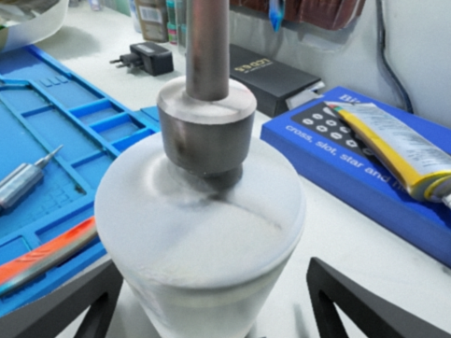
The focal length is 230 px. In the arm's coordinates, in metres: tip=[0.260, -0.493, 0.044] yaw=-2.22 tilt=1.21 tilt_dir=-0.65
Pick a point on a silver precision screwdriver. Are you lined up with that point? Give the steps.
Silver precision screwdriver: pixel (0, 199)
Where the gripper would land, going straight down: (216, 292)
Gap right in the image ~ -0.141 m
Gap up in the image ~ 0.053 m
Image right, in the arm's axes = (cos(yaw), sin(yaw)) = (cos(-2.22), sin(-2.22)) = (-0.605, -0.797)
Image up, in the arm's axes = (-sin(yaw), cos(yaw)) = (0.797, -0.605)
Move = gap right * image right + gap up * image up = -0.141 * (-0.605, -0.797) + 0.053 * (0.797, -0.605) = (0.128, 0.080) m
New position = tip + move = (0.260, -0.493) + (0.128, 0.080) = (0.388, -0.413) m
Distance to move = sqrt(0.128**2 + 0.080**2) = 0.151 m
Lined up (within 0.02 m)? 0.151 >= 0.02, so no
